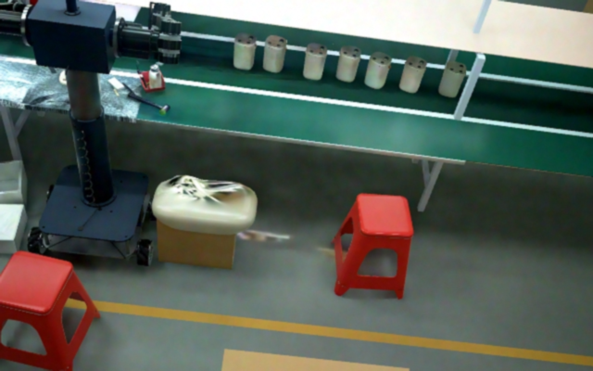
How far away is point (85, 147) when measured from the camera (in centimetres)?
304.2

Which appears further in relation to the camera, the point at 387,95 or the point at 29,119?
the point at 29,119

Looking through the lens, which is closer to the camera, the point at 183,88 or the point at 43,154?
the point at 183,88

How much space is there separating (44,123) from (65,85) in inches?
38.83

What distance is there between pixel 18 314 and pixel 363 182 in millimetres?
2205

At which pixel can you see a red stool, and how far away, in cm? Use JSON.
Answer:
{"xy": [388, 218], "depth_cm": 325.0}

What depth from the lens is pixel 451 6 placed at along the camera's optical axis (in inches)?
136.48

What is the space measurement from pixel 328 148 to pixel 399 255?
1.21 m

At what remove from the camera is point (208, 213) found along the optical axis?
10.396 ft

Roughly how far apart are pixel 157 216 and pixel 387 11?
1.59 m

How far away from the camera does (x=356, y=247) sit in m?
3.25

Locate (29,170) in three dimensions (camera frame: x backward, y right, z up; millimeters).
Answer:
(-3805, -1595, 91)

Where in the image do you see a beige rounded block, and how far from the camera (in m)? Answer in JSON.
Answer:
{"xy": [270, 57], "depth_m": 3.471}

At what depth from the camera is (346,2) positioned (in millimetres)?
3353

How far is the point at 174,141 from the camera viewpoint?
4131 mm

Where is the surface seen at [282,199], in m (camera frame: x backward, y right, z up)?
(-3.897, -0.088, -0.088)

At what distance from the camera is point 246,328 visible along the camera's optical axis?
3252 mm

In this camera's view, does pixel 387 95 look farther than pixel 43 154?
No

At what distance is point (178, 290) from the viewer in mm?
3357
